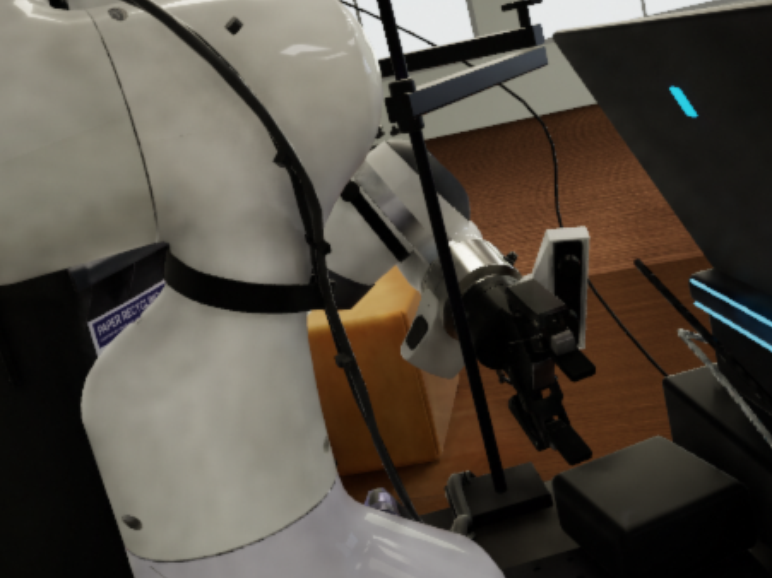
From this photo, how wide is the small black box at pixel column 663, row 541 in cm? Round it. -> Around 13 centimeters.
Depth to the small black box at pixel column 663, row 541, please. Report lengths in cm. Round it. -> Around 62 centimeters.
